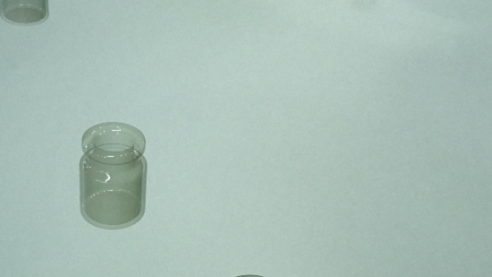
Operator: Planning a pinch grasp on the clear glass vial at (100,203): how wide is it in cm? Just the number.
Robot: 2.1
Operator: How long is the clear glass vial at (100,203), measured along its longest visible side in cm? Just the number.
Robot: 3.5
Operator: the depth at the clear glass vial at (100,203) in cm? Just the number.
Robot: 24.4
